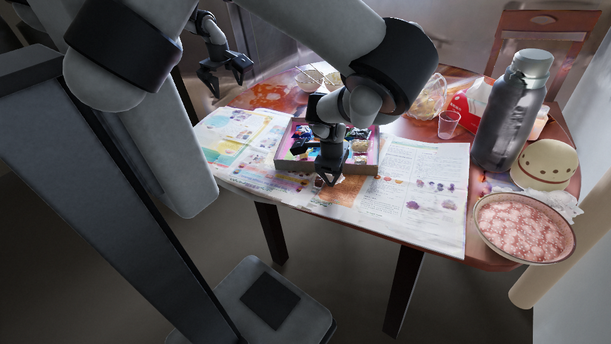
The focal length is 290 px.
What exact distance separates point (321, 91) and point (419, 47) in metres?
0.986

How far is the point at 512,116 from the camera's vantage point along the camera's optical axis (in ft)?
2.292

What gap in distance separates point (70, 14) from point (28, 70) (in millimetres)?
81

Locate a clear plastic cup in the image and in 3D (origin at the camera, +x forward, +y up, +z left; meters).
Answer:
(451,116), at (0.920, 0.172, -0.458)

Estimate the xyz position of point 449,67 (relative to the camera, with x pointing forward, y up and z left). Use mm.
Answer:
(1293, 457, -630)

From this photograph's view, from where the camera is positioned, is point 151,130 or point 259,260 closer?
point 151,130

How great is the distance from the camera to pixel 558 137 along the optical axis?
89.2 centimetres

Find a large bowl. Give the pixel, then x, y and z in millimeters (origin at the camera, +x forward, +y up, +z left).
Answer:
[519,214], at (644, -93, -468)

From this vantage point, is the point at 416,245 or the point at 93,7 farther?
the point at 416,245

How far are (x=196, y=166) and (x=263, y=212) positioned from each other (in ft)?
2.293

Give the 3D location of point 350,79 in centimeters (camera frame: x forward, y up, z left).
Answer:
(31.6, 9.9, -4.8)

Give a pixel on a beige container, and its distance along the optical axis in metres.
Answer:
(552,166), 0.674 metres

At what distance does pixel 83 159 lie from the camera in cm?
41.7

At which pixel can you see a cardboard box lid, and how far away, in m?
(303, 166), 0.867 m

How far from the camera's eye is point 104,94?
300mm

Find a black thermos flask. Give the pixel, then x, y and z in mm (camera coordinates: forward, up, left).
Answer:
[519,113], at (687, 136, -500)

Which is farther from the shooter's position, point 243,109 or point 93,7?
point 243,109

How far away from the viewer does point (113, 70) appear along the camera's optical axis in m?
0.287

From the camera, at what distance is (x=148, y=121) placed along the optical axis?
0.435m

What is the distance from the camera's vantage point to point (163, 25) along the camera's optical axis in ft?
1.004

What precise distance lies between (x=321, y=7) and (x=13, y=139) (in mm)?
388

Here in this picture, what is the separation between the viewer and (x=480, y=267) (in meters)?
0.636
